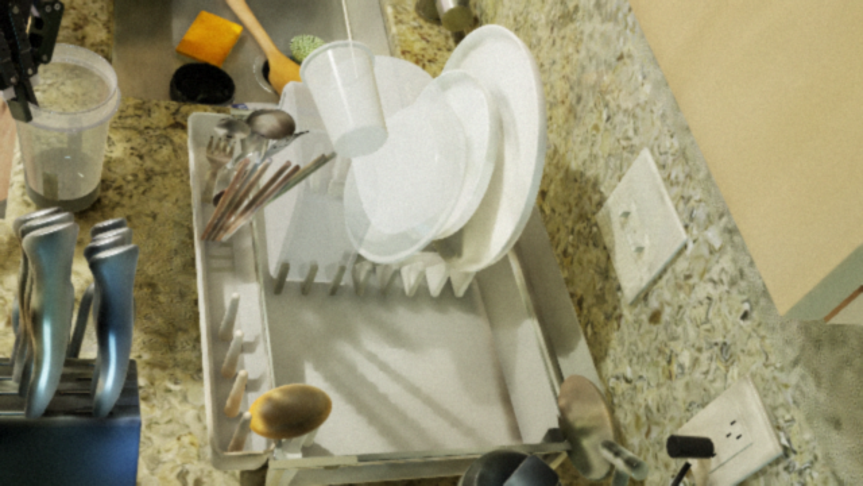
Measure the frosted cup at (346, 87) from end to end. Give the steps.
Physical size ≈ 11.2 cm
Endpoints: (326, 44), (377, 150)
Size in the image = √((377 − 326)² + (150 − 44)²) = 118 px
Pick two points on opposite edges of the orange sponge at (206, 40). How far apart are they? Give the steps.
Physical size ≈ 7.4 cm
Endpoints: (188, 30), (229, 54)
Size in the image = √((229 − 188)² + (54 − 30)²) = 48 px
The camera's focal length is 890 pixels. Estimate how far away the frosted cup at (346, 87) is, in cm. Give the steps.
Depth = focal length × physical size / size in the image = 890 × 11.2 / 118 = 84.5 cm
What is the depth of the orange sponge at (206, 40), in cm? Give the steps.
Depth = focal length × physical size / size in the image = 890 × 7.4 / 48 = 137.2 cm
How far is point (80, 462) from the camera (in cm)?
59.1
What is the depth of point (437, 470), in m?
0.85
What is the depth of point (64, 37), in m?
1.11
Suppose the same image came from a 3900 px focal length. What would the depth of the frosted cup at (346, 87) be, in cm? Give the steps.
Depth = focal length × physical size / size in the image = 3900 × 11.2 / 118 = 370.2 cm
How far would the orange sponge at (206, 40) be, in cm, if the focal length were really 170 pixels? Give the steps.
Depth = focal length × physical size / size in the image = 170 × 7.4 / 48 = 26.2 cm
